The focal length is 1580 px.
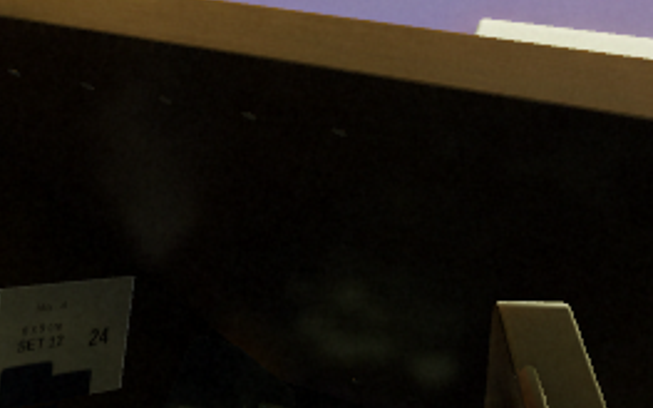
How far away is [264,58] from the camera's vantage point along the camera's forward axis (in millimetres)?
428

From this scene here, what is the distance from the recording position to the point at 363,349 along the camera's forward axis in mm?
693

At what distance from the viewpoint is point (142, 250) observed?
683mm

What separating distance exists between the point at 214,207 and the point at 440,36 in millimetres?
191

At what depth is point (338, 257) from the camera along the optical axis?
0.576 metres

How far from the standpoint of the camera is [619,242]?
452 mm

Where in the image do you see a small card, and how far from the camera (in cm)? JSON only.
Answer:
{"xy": [88, 319], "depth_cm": 69.0}

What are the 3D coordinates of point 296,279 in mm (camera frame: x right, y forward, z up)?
(-12, 628, -30)

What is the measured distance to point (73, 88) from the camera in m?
0.515

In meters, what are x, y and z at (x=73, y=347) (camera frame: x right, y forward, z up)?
(-0.110, 0.685, -0.062)

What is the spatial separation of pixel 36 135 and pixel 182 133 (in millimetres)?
92

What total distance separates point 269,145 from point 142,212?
0.146m

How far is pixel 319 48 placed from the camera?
421 mm

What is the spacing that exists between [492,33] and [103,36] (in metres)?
0.470

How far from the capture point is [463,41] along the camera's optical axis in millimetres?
403
